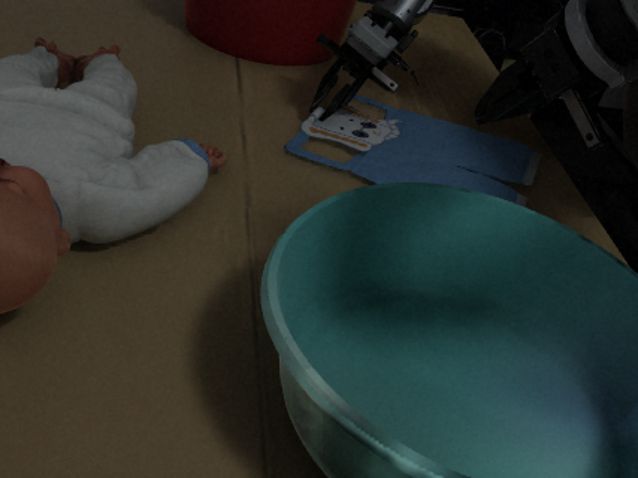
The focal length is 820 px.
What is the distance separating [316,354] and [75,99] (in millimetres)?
339

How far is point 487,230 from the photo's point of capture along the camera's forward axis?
2.392 ft

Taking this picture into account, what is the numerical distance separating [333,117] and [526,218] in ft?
1.138

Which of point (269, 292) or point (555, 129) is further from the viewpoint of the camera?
point (555, 129)

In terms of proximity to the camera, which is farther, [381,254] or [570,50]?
[381,254]

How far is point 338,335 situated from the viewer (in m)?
0.677

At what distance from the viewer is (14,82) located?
2.548 ft

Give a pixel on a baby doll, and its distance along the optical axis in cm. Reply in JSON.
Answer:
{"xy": [75, 179], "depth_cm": 66.7}

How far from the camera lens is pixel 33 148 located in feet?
2.206

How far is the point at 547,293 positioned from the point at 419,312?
114 mm

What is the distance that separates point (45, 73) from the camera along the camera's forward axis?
86.1cm

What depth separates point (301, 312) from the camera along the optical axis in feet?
2.156

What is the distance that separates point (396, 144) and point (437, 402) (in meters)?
0.409

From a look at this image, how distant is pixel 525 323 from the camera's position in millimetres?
730

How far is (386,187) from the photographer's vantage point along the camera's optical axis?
702mm

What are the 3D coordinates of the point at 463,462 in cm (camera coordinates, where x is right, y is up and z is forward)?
(10.5, -16.2, 59.2)

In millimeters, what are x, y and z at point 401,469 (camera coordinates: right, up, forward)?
(47, -131, 463)

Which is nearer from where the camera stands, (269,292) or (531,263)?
(269,292)
